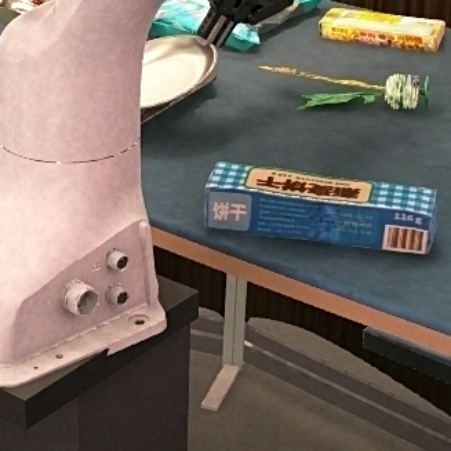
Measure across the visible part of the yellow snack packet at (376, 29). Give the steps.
Actual size ~ 15.6 cm
Edge pixels: (318, 22), (442, 37)
Size in pixels = sqrt((442 - 318)**2 + (37 - 22)**2) = 125 px
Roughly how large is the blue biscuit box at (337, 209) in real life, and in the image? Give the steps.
Actual size ~ 20.8 cm
Edge pixels: (204, 194), (437, 221)
Size in pixels = sqrt((437 - 204)**2 + (221 - 194)**2) = 235 px
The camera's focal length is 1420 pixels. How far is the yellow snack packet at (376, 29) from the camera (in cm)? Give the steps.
Depth = focal length * actual size / size in pixels = 1420 * 15.6 / 125 = 177.2 cm
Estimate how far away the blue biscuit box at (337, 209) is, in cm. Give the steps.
Depth = focal length * actual size / size in pixels = 1420 * 20.8 / 235 = 125.7 cm
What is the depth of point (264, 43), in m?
1.782
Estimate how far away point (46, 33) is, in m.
1.015
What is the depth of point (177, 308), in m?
1.130
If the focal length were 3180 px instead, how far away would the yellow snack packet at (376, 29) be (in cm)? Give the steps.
Depth = focal length * actual size / size in pixels = 3180 * 15.6 / 125 = 396.9 cm
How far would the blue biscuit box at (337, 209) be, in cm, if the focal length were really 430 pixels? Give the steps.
Depth = focal length * actual size / size in pixels = 430 * 20.8 / 235 = 38.1 cm
